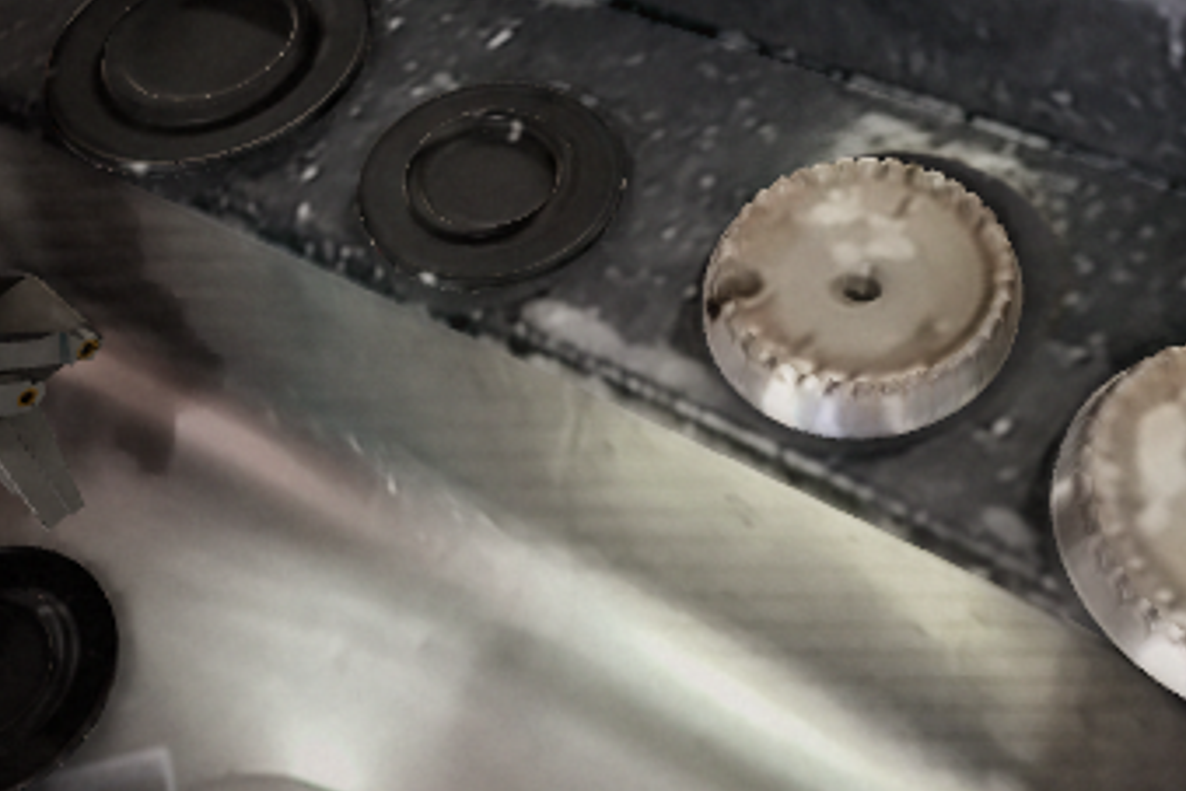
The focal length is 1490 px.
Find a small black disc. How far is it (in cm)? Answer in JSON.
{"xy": [460, 222], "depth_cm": 36.6}
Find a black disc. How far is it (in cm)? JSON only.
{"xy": [22, 666], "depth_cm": 45.0}
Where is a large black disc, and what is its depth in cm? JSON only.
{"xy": [141, 99], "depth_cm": 40.3}
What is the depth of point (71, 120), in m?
0.406
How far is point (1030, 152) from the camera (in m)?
0.364
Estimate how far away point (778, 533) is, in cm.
33.4
